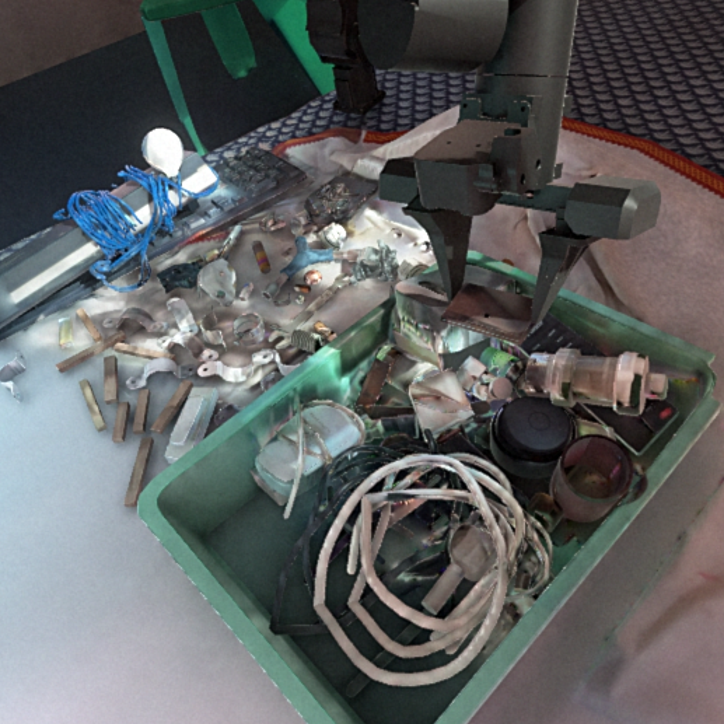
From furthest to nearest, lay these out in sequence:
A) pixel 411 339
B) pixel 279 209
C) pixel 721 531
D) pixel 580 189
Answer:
pixel 279 209
pixel 411 339
pixel 721 531
pixel 580 189

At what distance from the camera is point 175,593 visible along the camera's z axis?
472 millimetres

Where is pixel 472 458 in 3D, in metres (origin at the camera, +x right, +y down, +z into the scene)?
(0.082, 0.071, 0.433)

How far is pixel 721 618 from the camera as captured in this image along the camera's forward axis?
1.174ft

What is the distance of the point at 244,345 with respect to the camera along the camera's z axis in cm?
66.0

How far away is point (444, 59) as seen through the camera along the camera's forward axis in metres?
0.329

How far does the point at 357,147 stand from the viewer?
0.893 m

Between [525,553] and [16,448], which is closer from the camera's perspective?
[525,553]

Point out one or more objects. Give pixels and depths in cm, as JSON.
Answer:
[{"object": "brown rectangular plate", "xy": [469, 305], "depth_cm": 45.2}, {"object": "charger", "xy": [322, 432], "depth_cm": 49.3}, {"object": "white round bulb", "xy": [160, 143], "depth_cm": 72.5}]

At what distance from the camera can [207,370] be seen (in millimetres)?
616

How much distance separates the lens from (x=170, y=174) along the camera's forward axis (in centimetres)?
75.3

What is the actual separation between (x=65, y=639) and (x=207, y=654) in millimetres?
113

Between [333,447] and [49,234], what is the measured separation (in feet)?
1.516

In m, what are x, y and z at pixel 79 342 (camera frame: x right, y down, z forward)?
(-0.310, -0.021, 0.685)

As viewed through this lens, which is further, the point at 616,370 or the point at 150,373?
the point at 150,373

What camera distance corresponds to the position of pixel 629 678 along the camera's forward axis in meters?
0.352

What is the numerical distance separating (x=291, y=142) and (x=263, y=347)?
0.403m

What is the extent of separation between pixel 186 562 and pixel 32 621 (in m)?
0.160
